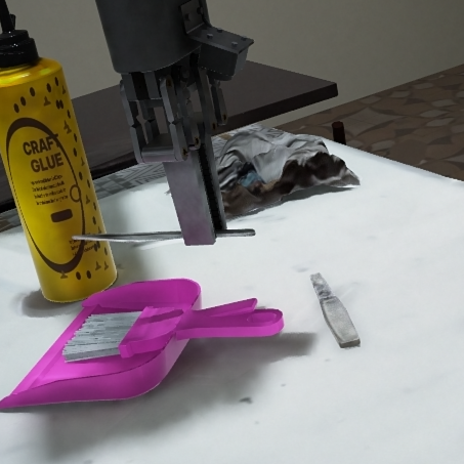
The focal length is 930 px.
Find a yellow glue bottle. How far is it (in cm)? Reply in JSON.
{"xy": [15, 117], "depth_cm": 67.0}
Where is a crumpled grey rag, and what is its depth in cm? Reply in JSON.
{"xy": [298, 165], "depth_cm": 82.7}
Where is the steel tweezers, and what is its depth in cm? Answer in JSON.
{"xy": [127, 239], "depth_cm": 62.2}
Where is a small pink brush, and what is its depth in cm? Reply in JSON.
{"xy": [123, 339], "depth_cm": 61.8}
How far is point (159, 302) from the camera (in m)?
0.682
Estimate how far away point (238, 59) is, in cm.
55.9
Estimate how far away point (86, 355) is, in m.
0.625
